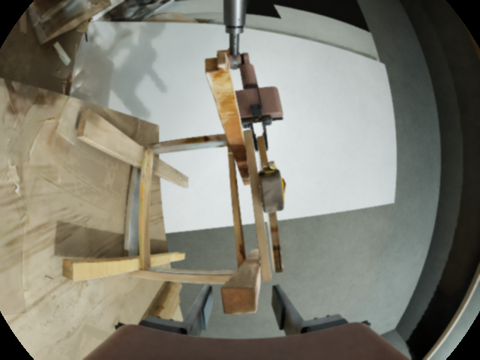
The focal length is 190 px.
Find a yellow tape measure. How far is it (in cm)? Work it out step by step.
Location: (274, 202)
Endpoints: (269, 161), (276, 211)
Apparent size = √((276 - 269)² + (211 - 161)²) = 50 px
True size ≈ 8.8 cm
Distance from the camera = focal length × true size / apparent size = 190 × 8.8 / 50 = 33.4 cm
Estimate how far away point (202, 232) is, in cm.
159.1
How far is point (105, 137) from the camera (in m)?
0.252
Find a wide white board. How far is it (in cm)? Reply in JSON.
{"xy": [274, 237], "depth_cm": 37.9}
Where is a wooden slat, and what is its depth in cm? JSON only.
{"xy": [142, 200], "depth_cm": 35.1}
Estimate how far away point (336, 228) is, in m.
1.514
